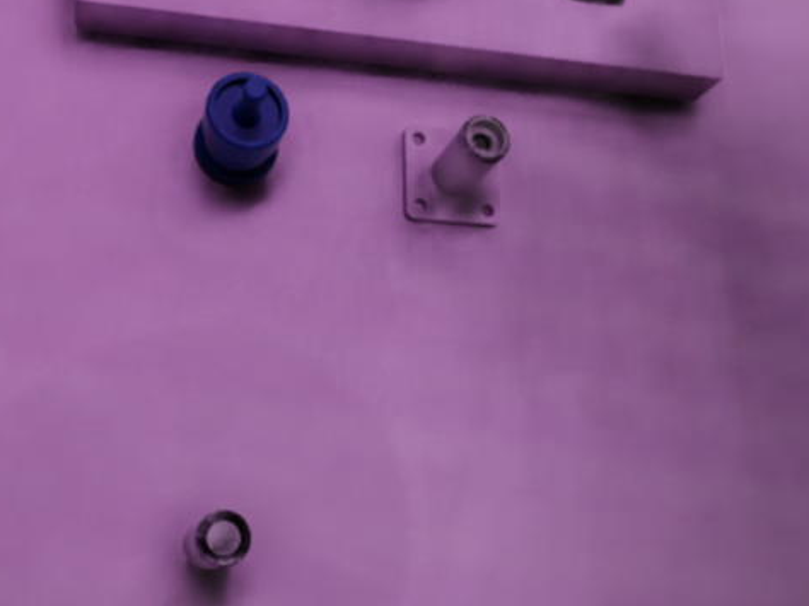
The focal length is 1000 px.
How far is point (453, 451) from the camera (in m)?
0.166
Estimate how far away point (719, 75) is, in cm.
18.4
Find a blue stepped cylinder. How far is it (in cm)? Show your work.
Position in the image: (236, 159)
Edges: (203, 117), (279, 142)
Apparent size = √((279 - 203)² + (142 - 117)²) = 80 px
Real size ≈ 1.2 cm
Distance from the camera = focal length · real size / apparent size = 1000 · 1.2 / 80 = 15.0 cm
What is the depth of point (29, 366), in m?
0.155
